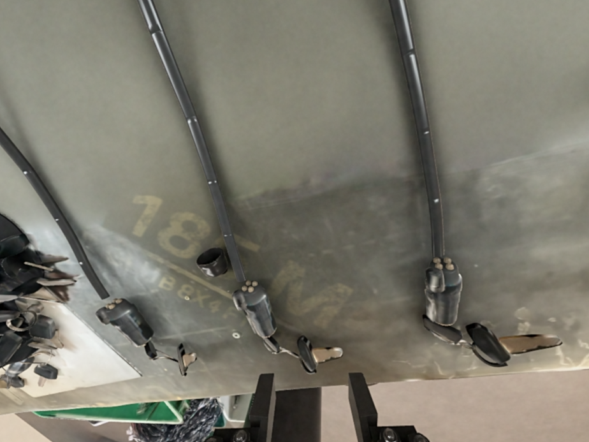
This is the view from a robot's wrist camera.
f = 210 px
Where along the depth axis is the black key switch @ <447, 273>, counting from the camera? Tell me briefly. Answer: It's roughly 12.4 cm from the lens.
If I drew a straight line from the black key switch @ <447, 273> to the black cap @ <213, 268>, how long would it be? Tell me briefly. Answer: Looks like 15.1 cm.
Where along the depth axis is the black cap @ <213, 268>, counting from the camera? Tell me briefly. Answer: 14.7 cm, roughly.
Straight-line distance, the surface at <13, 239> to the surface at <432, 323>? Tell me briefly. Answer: Roughly 34.5 cm.
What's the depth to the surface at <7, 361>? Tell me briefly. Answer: The surface at <7, 361> sits about 22.9 cm away.
